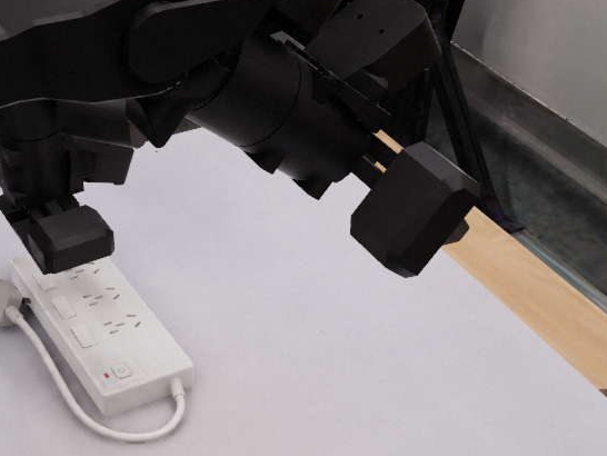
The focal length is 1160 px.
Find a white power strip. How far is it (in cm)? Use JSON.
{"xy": [108, 368], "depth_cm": 97.3}
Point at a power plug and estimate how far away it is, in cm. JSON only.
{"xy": [7, 305], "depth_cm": 103.5}
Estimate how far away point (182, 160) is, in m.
1.271
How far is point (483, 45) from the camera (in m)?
2.559
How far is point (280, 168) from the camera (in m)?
0.630
